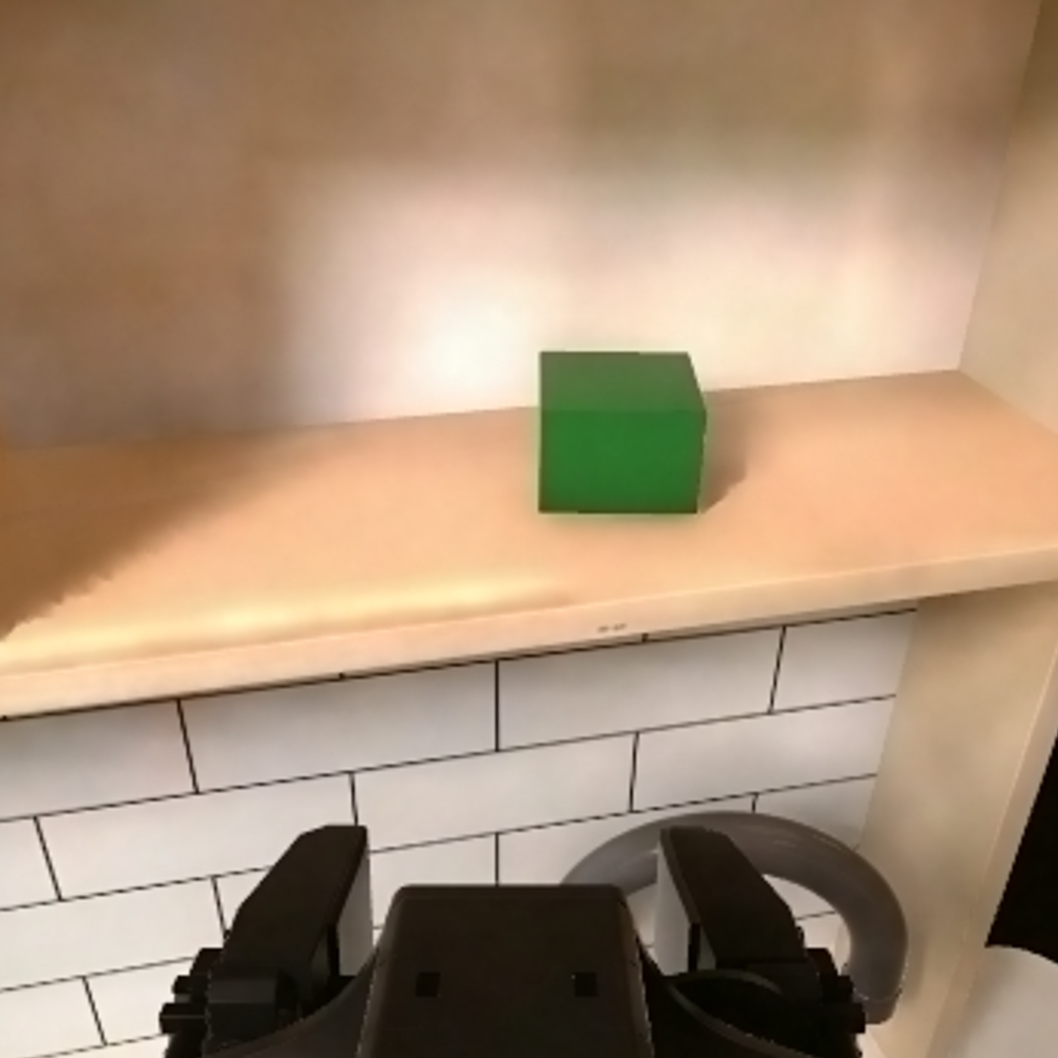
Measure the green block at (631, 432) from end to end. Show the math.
Real span ≈ 3.7 cm
Edges: (538, 432), (705, 432)
Span in the image = 705 - 538 = 167 px
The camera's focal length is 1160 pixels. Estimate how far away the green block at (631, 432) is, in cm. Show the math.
Distance = focal length × real span / span in the image = 1160 × 3.7 / 167 = 25.7 cm
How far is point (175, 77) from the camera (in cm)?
26.3
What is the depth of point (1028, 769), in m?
0.354
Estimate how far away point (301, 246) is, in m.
0.290
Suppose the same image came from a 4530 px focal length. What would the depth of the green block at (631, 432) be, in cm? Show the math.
Distance = focal length × real span / span in the image = 4530 × 3.7 / 167 = 100.4 cm
